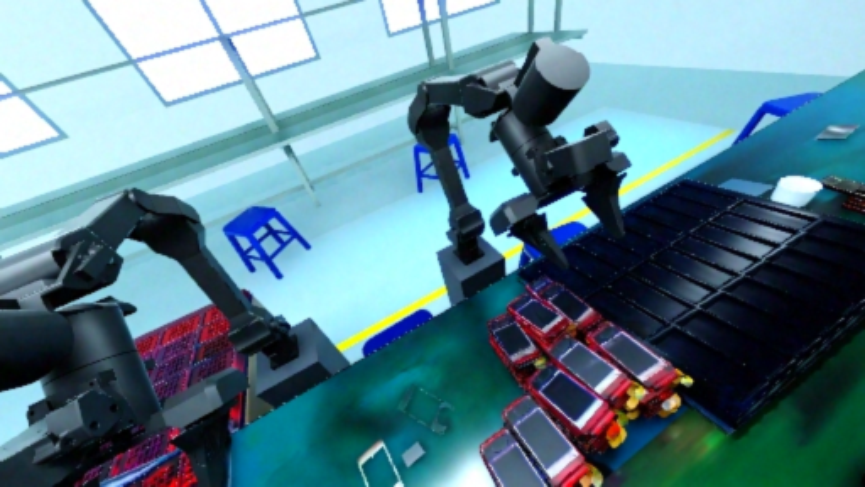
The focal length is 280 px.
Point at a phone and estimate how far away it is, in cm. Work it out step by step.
Location: (504, 325)
Edges: (499, 316), (531, 366)
Size in the image = sqrt((531 - 499)^2 + (366 - 316)^2) = 59 px
Real size ≈ 11.1 cm
Depth = focal length * real size / size in the image = 280 * 11.1 / 59 = 52.7 cm
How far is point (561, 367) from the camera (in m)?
0.455
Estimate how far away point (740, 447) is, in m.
0.392
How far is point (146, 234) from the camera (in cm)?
45.3
